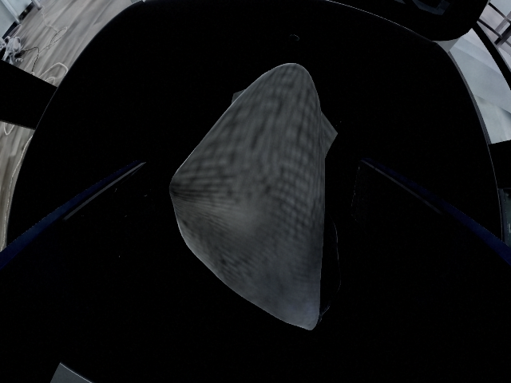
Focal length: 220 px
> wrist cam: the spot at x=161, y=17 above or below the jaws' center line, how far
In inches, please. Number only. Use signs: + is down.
-5.9
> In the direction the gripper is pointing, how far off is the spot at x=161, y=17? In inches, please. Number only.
6.9
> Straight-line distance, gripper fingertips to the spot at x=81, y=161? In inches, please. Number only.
5.8
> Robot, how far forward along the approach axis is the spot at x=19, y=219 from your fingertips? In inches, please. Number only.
0.7
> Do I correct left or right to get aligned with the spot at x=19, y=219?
left
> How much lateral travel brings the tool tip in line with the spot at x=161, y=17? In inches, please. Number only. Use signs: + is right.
-4.2
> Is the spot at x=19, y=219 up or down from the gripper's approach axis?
down
